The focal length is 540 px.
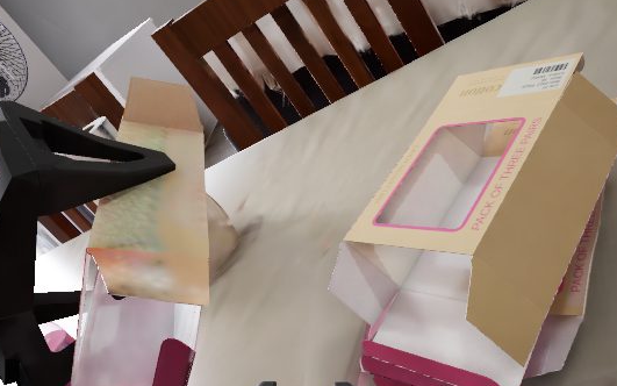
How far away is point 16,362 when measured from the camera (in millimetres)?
265

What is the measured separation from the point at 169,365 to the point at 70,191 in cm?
8.0

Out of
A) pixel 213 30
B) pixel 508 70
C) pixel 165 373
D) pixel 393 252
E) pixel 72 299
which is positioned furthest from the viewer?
pixel 213 30

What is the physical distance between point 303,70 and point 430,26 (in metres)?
0.753

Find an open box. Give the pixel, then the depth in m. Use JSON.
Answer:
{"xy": [145, 227], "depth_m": 0.223}

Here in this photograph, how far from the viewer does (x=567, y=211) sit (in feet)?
0.938

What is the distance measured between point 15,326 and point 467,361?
232 millimetres

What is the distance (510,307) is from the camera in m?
0.254

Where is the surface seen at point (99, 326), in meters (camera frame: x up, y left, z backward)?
(-0.072, 0.113, -0.288)

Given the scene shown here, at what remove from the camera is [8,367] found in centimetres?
26.4

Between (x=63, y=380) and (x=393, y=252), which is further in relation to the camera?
(x=393, y=252)

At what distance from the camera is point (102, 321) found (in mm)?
292

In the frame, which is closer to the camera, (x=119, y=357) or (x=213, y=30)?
(x=119, y=357)

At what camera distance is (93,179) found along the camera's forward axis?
220mm

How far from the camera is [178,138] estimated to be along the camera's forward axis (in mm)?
299

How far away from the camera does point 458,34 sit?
58.69 inches

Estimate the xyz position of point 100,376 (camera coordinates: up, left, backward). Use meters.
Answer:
(-0.089, 0.102, -0.262)

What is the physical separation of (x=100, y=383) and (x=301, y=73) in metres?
1.384
